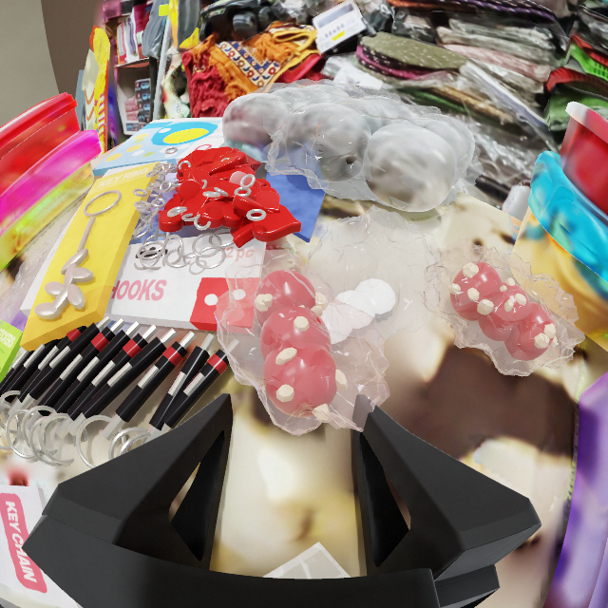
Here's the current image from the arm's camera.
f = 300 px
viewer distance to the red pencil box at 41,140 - 15 cm.
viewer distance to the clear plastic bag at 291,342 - 9 cm.
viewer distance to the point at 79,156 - 19 cm.
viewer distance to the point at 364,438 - 10 cm.
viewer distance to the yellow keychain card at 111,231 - 15 cm.
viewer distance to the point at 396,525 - 7 cm.
